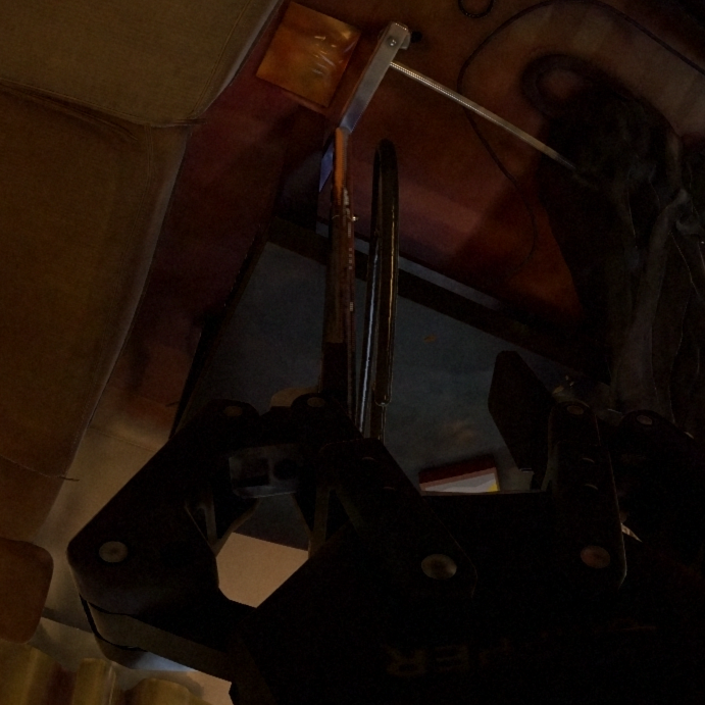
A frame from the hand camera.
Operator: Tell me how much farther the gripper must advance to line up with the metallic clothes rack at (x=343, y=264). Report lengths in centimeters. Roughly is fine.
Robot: about 28 cm
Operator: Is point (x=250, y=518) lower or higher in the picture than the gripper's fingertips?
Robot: lower
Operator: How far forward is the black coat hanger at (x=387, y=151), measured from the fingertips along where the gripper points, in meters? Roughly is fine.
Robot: about 0.05 m
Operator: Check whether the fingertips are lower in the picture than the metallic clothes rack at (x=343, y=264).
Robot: yep
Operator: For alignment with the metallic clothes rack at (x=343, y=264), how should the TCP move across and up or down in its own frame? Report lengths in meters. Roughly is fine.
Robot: left by 0.02 m, then down by 0.04 m
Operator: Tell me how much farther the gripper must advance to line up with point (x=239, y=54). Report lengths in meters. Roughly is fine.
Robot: about 0.30 m
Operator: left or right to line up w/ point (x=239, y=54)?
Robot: left
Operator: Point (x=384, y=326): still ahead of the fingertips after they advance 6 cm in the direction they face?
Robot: nope
